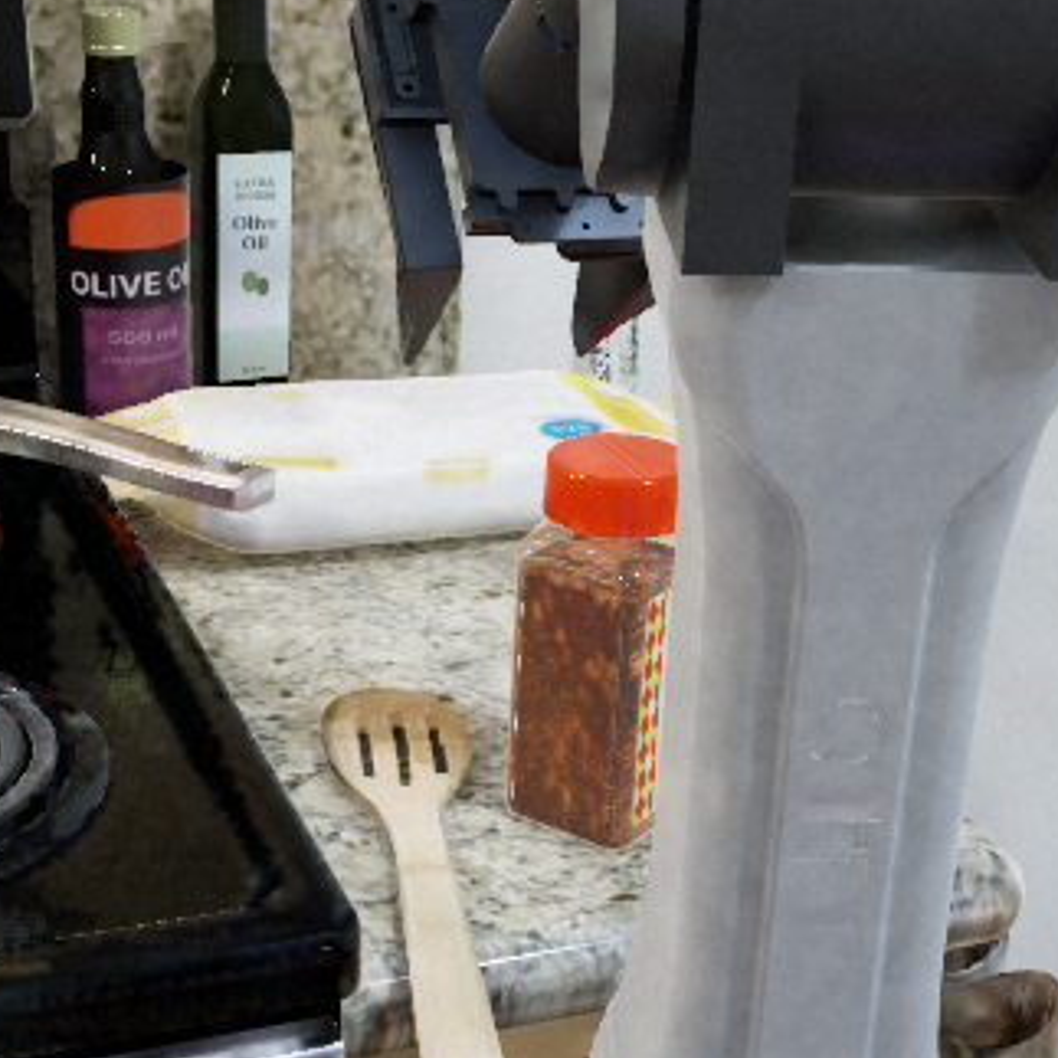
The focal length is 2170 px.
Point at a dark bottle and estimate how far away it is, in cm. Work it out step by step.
Position in the image: (119, 361)
Opposite edges: (52, 238), (189, 232)
Apparent size = √((189 - 52)² + (238 - 232)²) = 137 px
Physical size ≈ 7.2 cm
Depth = focal length × physical size / apparent size = 2170 × 7.2 / 137 = 114.0 cm
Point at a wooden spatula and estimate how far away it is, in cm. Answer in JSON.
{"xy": [453, 1046], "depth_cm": 69.5}
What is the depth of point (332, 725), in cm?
89.4
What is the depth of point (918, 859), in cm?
36.6
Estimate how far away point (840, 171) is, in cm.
32.2
